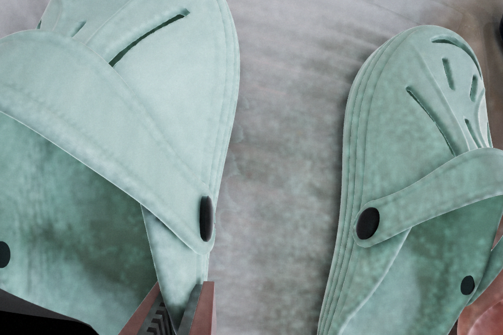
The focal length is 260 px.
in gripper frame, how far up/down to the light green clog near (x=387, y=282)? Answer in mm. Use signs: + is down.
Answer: 28
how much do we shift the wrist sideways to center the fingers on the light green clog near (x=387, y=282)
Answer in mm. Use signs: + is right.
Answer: 105
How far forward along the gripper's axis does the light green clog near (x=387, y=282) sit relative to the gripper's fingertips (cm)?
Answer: 4.6
